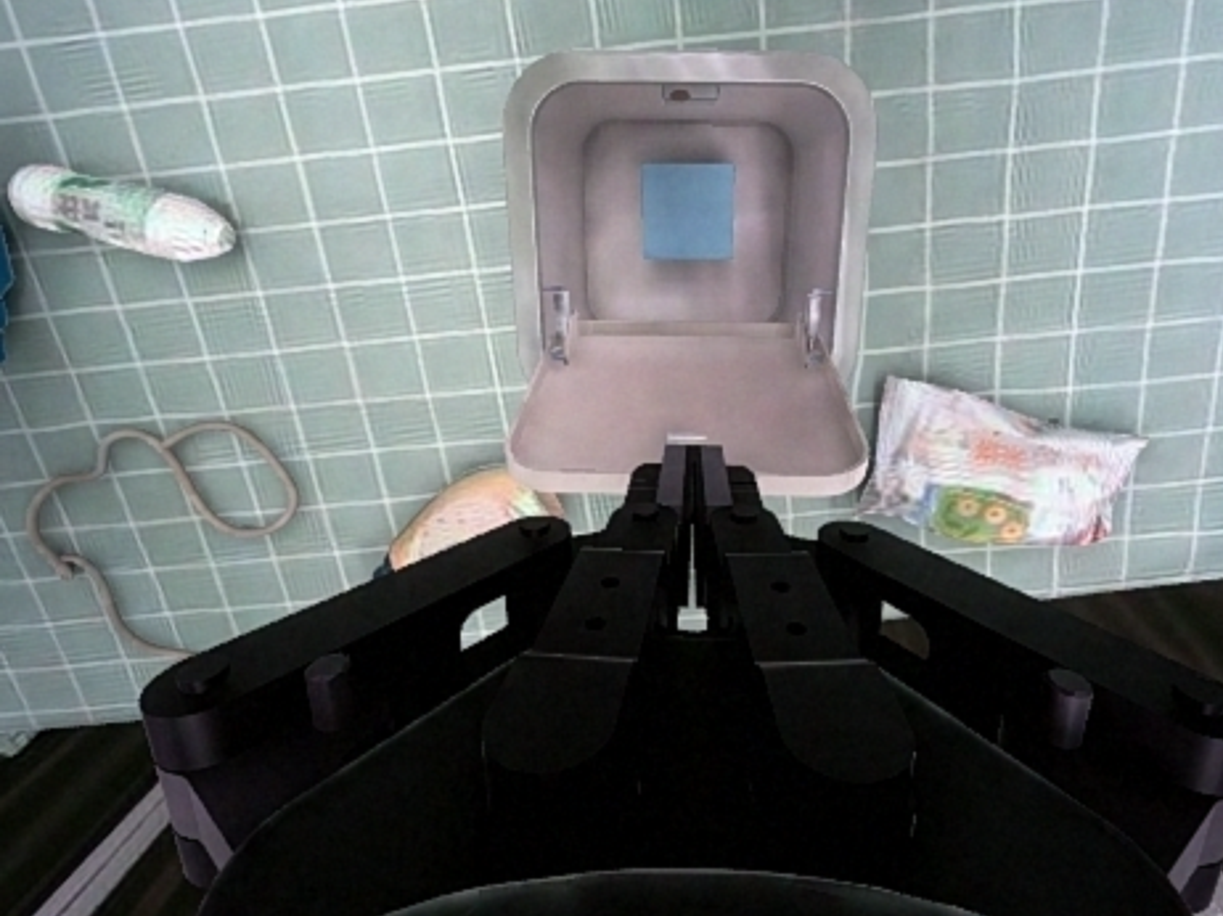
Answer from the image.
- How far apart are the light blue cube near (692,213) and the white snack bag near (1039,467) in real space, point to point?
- 274 millimetres.
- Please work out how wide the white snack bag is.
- 90 millimetres.
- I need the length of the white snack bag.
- 171 millimetres.
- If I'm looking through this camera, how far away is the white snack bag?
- 424 millimetres.
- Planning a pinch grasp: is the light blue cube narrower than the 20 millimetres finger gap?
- No.
